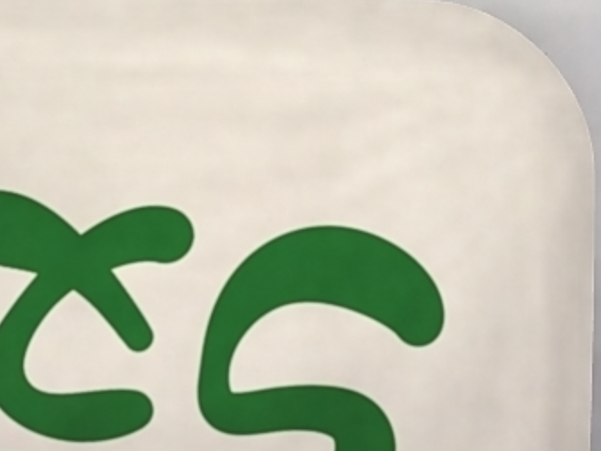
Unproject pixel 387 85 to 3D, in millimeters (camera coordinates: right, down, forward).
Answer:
(9, -14, 146)

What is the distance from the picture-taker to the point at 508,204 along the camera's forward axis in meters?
0.145

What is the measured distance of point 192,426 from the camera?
0.458 ft

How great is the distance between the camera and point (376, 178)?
0.144 meters

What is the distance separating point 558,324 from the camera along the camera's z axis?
0.483 feet

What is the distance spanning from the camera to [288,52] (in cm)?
14.7

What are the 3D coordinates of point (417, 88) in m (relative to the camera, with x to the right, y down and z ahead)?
(0.012, -0.014, 0.146)

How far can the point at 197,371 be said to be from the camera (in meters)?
0.140

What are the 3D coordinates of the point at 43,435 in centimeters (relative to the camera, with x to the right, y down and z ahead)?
(-2.5, 2.0, 14.0)

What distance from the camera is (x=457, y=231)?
14.4cm

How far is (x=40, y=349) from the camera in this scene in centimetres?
14.1

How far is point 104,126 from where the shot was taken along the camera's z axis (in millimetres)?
144
